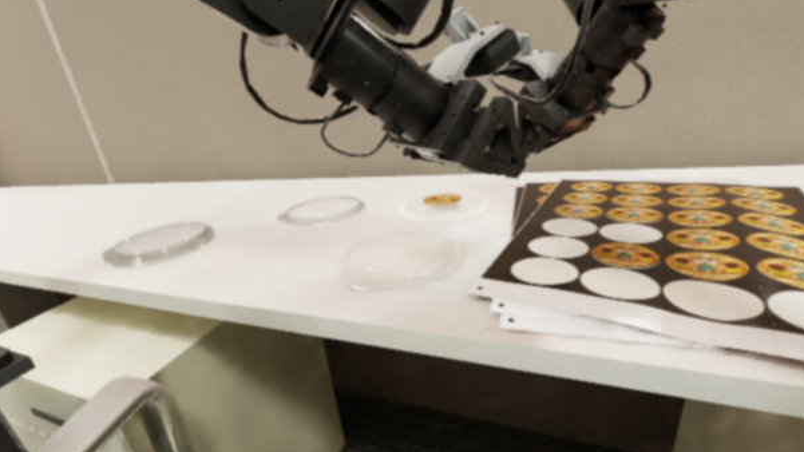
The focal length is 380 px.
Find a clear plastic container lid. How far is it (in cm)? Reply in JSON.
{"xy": [397, 252], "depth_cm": 46.9}
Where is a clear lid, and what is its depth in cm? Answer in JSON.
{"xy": [476, 203], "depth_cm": 61.2}
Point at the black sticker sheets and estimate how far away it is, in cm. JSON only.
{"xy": [507, 308], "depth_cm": 34.0}
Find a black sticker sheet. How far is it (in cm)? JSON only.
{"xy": [606, 333], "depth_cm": 29.6}
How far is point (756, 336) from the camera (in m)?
0.268
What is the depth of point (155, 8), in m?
0.976
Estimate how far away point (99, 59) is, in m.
1.117
